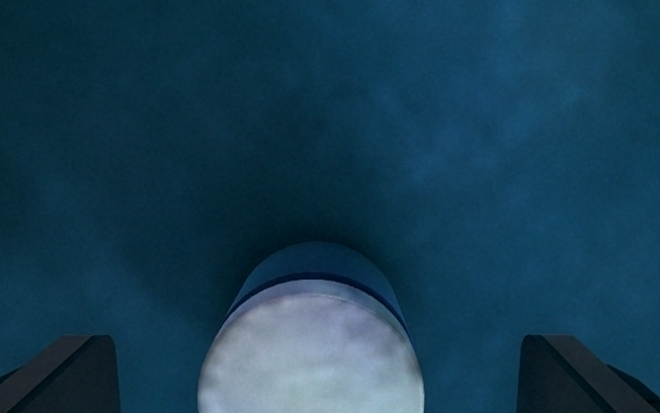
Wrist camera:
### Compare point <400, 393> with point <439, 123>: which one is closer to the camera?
point <400, 393>

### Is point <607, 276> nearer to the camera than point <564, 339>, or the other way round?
point <564, 339>

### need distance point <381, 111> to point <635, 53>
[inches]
roughly 2.2 inches

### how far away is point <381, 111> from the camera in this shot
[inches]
roughly 4.5 inches

